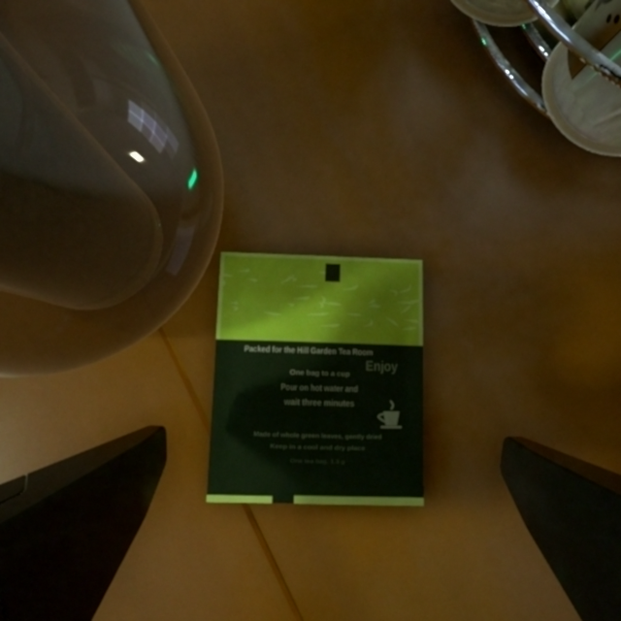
Give the depth of the green packet near (315, 347) relative to the camera. Reply in plain English.
Roughly 4.9 inches.
Relative to the camera, is point (580, 569) nearer than point (584, 444)?
yes
Depth order question: does point (254, 269) come after point (121, 446) going away from the camera?
yes
what depth is point (350, 88) at
Reply in plain English.
Maybe 5.5 inches.
